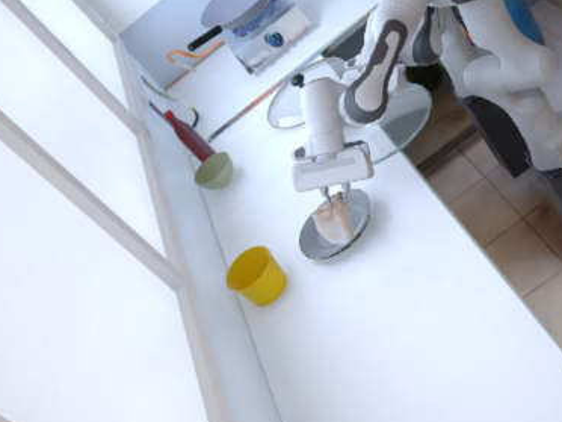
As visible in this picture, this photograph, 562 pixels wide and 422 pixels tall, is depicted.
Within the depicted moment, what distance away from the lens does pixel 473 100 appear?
2.818m

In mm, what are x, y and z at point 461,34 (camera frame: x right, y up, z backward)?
(590, 578, -2737)

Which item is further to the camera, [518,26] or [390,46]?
[518,26]

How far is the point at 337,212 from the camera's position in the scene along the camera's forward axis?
1964 mm

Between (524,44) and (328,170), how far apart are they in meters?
0.641

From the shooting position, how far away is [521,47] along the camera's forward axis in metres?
2.152

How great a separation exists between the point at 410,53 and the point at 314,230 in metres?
0.539

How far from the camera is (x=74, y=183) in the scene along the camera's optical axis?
5.308ft

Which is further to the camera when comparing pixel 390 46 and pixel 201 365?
pixel 390 46

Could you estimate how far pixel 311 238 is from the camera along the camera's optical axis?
2.218 m

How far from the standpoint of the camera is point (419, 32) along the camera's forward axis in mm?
2237

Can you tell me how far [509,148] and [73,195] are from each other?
182.7cm

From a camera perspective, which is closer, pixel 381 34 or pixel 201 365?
pixel 201 365

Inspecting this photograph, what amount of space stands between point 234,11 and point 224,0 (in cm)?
6.7

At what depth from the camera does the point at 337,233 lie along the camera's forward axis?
2011mm

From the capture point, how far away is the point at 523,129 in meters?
2.325

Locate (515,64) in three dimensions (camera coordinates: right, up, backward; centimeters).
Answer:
(60.9, 38.0, -216.0)

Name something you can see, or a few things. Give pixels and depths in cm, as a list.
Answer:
- yellow tub (245, 277): 223.9 cm
- dark red bottle (204, 153): 284.1 cm
- wok (233, 5): 324.3 cm
